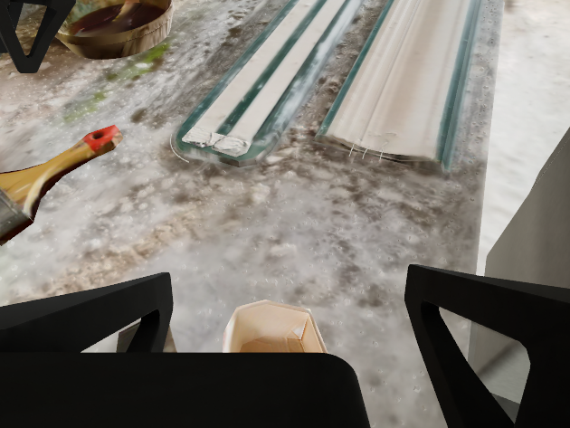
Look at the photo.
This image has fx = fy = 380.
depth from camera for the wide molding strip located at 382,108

~0.483 metres

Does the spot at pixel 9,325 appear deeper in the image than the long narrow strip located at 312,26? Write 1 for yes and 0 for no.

0

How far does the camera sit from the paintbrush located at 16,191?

~0.407 metres

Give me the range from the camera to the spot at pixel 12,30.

~0.302 metres

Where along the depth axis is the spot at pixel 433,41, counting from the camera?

~0.579 metres

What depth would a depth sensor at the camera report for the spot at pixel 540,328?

~0.069 metres

